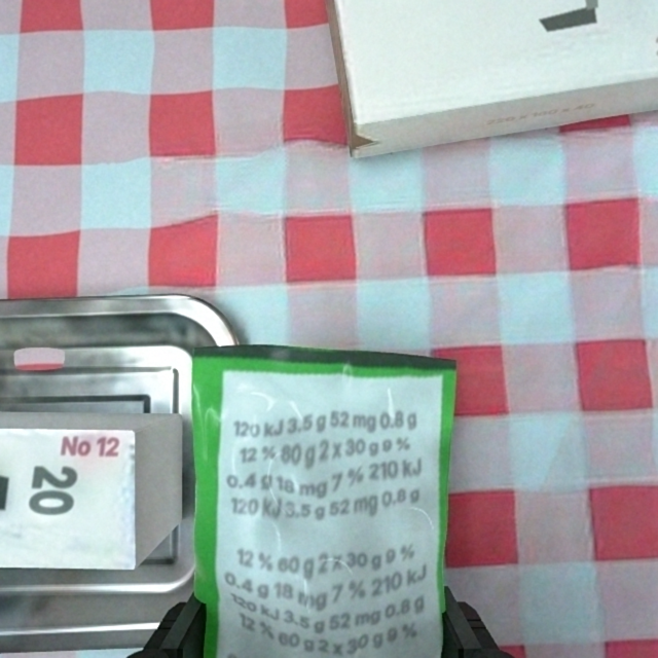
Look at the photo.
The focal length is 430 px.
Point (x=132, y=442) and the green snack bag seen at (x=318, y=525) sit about 0.093 m from each other.
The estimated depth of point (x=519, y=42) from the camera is 0.219 m.
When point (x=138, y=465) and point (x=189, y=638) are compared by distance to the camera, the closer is point (x=189, y=638).
